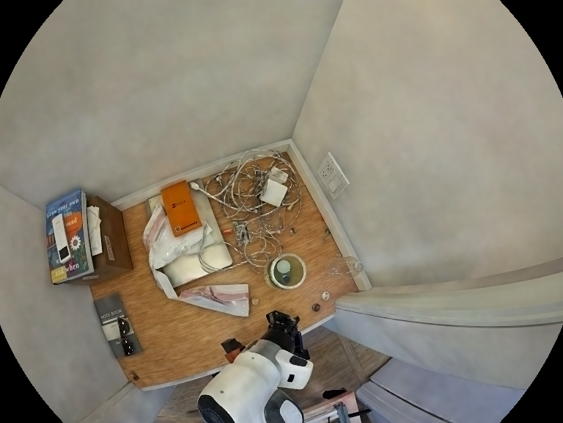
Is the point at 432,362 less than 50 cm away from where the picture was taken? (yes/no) yes
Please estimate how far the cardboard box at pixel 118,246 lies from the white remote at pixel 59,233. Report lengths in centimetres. 19.4 cm
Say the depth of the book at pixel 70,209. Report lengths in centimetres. 36.0 cm
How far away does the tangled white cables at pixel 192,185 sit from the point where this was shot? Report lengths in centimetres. 62.6 cm
